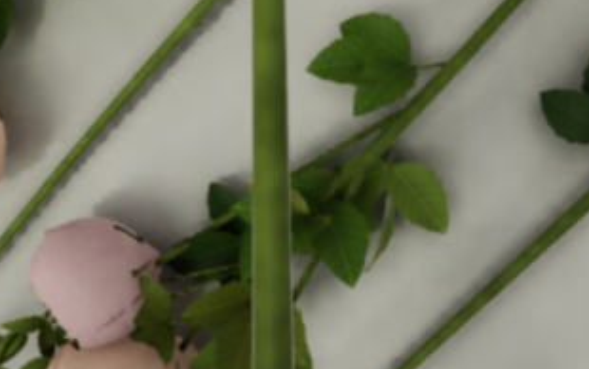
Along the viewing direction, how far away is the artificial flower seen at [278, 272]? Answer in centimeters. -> About 8.3 cm.
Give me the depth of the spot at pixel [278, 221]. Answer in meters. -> About 0.084 m from the camera.
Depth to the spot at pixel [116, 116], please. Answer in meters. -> That's 0.265 m.
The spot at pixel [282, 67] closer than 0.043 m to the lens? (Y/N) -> N.
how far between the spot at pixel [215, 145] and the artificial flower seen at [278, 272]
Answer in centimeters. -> approx 18.5 cm
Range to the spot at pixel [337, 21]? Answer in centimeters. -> I'd estimate 26.0 cm.
